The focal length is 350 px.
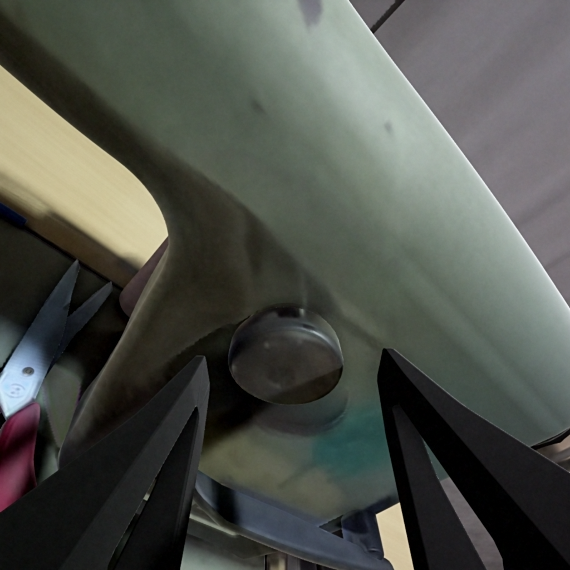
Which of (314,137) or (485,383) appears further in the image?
(485,383)

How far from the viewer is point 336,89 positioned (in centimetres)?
8.7

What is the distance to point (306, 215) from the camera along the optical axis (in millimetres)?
99

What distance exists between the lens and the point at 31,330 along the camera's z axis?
0.197 metres

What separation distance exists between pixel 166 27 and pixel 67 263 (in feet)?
0.739

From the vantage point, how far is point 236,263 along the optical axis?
10.4 cm

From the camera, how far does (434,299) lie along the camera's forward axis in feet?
0.380

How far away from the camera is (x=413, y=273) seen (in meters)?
0.111

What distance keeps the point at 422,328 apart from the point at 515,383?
5.2 cm

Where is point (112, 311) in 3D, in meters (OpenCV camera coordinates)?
(-0.126, 0.019, 0.258)

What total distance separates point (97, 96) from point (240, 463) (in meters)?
0.153

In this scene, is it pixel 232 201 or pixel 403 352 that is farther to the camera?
pixel 403 352

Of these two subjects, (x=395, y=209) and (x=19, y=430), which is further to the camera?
(x=19, y=430)

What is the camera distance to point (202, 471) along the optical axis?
16.8 cm

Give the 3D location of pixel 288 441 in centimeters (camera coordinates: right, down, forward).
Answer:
(0.1, 7.0, 15.7)

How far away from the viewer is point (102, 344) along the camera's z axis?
0.235m

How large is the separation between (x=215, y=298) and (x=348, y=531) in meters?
0.150

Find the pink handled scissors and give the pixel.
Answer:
[21,429]
